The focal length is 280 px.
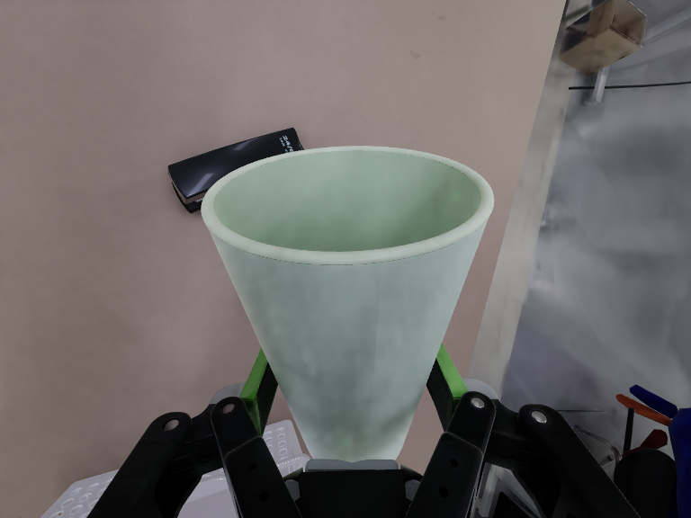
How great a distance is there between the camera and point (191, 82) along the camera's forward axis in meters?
0.262

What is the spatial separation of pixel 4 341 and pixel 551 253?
199.6cm

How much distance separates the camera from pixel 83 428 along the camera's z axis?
0.251 metres

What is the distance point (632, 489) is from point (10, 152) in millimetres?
2051

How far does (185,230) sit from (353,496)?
0.259 m

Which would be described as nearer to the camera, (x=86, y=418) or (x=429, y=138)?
(x=86, y=418)

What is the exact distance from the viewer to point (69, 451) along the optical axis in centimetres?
24.9

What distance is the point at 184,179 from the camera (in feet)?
0.711

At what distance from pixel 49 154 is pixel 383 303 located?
319 mm

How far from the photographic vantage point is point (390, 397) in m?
0.098

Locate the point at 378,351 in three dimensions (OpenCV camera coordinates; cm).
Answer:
(0.9, 2.5, 7.8)

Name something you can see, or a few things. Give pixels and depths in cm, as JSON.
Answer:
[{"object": "light green cup", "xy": [381, 284], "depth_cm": 6.1}]

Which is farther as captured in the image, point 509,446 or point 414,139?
point 414,139

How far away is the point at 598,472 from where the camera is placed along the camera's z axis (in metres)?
0.080

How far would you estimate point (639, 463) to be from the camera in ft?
3.955

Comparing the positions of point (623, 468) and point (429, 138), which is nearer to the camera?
point (429, 138)

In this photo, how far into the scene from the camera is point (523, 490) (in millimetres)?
1321

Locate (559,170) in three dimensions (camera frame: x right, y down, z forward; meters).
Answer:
(1.200, -0.498, 1.593)
